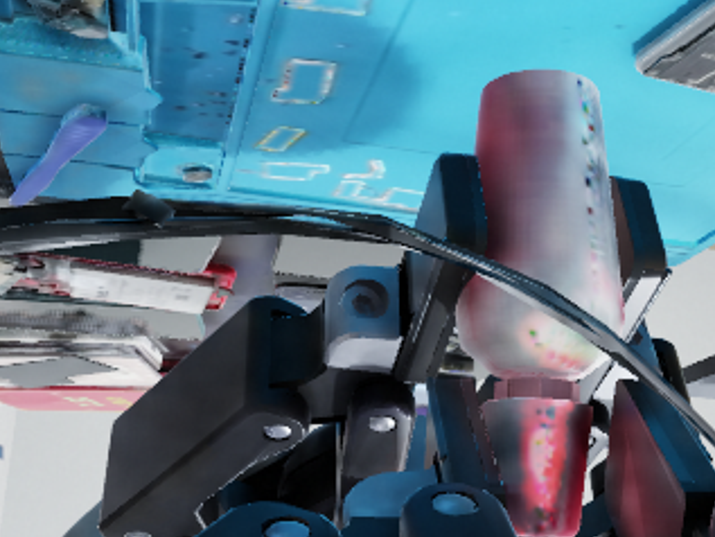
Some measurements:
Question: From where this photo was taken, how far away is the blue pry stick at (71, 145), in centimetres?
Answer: The blue pry stick at (71, 145) sits about 38.5cm away.

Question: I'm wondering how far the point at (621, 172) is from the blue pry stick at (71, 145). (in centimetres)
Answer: Just about 20.4cm.

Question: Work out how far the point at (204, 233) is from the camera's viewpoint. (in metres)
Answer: It's roughly 0.109m from the lens.

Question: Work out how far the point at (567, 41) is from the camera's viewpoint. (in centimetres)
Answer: Looks like 33.3cm.

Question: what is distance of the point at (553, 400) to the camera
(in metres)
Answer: 0.165m.

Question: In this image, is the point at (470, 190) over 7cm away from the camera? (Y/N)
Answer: Y

